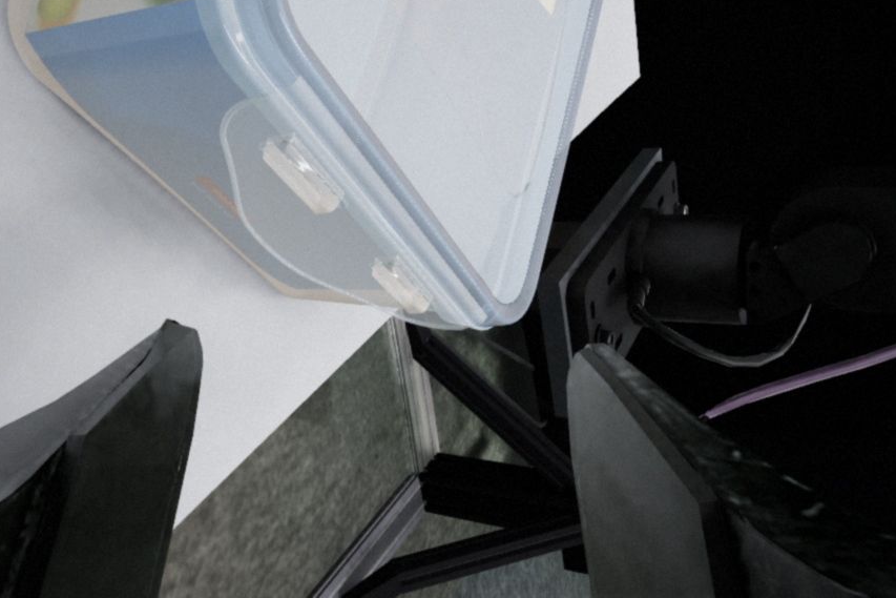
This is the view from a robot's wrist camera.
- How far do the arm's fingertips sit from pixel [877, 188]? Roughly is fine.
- 36 centimeters
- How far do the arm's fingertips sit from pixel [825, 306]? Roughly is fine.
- 37 centimeters
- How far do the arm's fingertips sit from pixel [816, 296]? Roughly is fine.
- 36 centimeters
